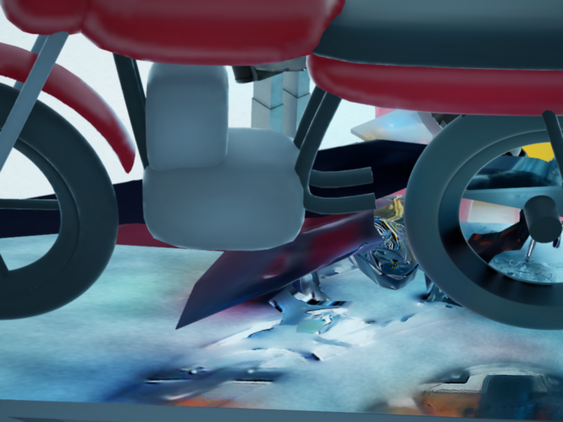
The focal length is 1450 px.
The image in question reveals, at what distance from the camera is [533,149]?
4752mm

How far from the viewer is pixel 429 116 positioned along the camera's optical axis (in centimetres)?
455.3

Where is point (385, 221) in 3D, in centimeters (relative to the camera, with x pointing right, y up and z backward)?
(25.5, -2.6, -355.8)

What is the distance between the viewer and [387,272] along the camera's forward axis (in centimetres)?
339.8

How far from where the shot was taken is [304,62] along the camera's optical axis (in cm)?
316.4

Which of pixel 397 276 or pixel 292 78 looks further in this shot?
pixel 292 78

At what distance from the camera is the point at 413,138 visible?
4340mm

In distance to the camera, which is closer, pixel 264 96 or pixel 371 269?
pixel 371 269

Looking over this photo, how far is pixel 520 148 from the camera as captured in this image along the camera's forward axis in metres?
3.564

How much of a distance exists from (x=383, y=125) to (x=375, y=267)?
1063 millimetres

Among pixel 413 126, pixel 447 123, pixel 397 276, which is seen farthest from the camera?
pixel 413 126

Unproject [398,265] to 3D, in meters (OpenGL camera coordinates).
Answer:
(0.279, -0.129, -3.438)

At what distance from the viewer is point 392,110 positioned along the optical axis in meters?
4.574

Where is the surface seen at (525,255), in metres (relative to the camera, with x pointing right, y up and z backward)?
(0.600, -0.110, -3.562)

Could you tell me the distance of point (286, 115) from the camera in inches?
151.80

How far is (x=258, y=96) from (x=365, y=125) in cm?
71.0

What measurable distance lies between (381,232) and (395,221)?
5.1cm

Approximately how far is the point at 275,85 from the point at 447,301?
0.735m

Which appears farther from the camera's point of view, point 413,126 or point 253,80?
point 413,126

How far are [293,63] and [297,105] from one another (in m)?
0.597

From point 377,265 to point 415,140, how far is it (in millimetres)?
955

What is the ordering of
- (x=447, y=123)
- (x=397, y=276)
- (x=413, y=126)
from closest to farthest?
(x=397, y=276) < (x=447, y=123) < (x=413, y=126)

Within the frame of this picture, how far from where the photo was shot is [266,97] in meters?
3.737
